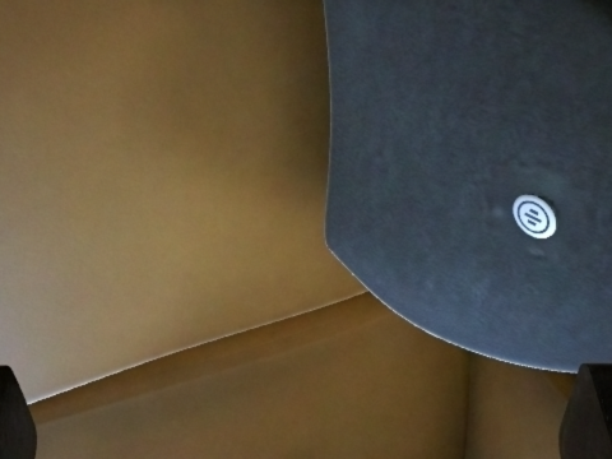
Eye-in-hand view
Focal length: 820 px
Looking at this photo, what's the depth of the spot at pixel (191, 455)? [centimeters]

Estimated at 62.2 cm.

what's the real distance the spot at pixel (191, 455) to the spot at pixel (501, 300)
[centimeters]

Close to 32.4 cm.

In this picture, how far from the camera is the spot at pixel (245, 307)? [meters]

Maybe 0.569 m.

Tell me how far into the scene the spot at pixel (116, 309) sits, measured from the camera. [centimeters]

Approximately 51.3 cm.

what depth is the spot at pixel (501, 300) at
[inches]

The spot at pixel (501, 300) sits about 15.3 in away.

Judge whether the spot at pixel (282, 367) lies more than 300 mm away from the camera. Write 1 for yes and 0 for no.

1

